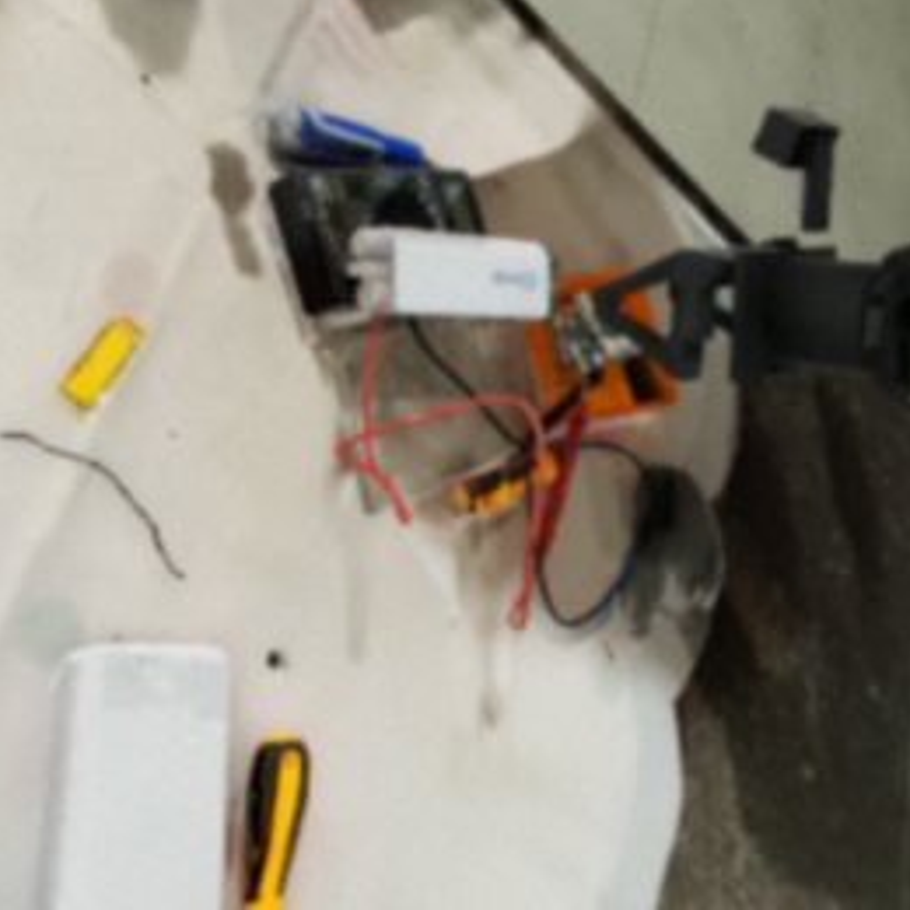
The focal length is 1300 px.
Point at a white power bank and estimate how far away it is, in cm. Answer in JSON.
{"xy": [162, 764], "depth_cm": 48.4}
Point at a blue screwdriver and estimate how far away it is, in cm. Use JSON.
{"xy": [348, 134], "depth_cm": 62.9}
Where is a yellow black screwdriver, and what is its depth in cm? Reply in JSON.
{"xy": [285, 810], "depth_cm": 51.4}
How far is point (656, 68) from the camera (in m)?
2.348
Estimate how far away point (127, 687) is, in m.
0.480
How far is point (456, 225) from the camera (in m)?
0.675
